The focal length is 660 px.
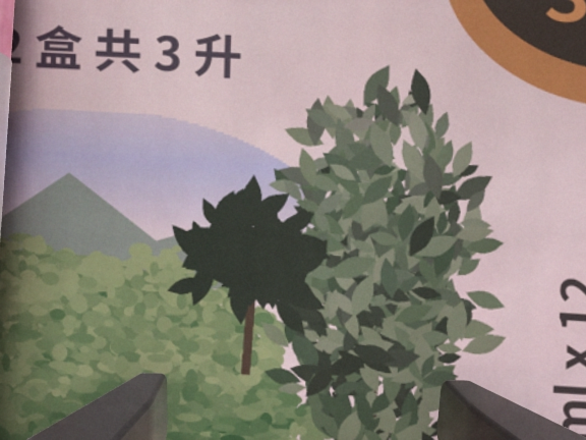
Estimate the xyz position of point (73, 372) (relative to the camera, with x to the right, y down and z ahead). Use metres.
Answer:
(-0.050, 0.035, 0.149)

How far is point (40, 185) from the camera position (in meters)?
0.149

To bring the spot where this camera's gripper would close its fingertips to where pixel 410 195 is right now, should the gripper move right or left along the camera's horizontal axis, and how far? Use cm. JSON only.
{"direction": "right", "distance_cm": 2.5}

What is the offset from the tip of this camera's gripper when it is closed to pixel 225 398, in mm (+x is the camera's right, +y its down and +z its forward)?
(-17, 10, 43)

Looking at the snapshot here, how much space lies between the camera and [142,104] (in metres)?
0.150

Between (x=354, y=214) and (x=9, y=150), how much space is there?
8.1 cm

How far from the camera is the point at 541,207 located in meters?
0.154

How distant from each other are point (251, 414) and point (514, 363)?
0.199 feet

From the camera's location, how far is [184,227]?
15.0cm

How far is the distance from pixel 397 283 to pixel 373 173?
0.084ft

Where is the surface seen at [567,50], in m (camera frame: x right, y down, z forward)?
(0.062, -0.038, 0.154)

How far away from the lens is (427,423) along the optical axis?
0.151m

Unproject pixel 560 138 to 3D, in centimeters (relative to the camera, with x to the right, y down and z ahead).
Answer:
(6.1, -1.9, 15.4)

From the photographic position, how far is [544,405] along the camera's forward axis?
154mm

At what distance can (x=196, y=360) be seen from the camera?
150 mm

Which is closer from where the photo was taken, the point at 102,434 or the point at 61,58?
the point at 102,434

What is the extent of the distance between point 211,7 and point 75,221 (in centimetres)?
5.8

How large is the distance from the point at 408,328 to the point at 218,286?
1.74 inches

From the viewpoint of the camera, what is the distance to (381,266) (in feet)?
0.496

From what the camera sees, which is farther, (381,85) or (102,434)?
(381,85)

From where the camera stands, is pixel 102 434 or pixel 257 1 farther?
pixel 257 1

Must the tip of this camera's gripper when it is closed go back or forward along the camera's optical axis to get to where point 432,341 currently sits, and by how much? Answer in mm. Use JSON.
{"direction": "forward", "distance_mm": 45}

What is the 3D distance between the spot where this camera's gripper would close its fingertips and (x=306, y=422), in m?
0.046

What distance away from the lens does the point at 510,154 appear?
0.153 m

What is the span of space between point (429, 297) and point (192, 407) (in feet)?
0.195
